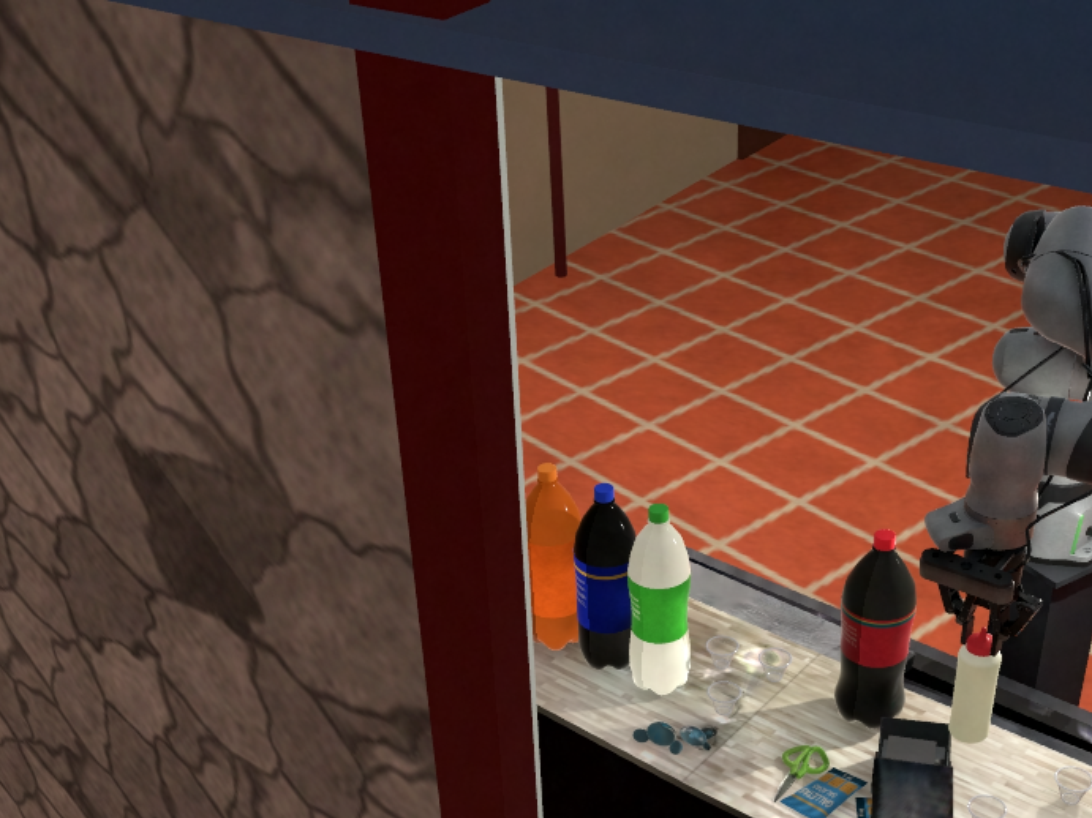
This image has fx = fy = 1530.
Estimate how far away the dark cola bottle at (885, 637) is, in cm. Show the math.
Physical size ≈ 9.9 cm
Edges: (840, 634), (910, 639)
Size in pixels = √((910 − 840)² + (639 − 634)²) = 70 px
Distance = focal length × physical size ÷ size in pixels = 1530 × 9.9 ÷ 70 = 216.4 cm
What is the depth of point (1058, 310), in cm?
200.3
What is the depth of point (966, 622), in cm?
205.5
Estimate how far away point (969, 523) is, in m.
1.924
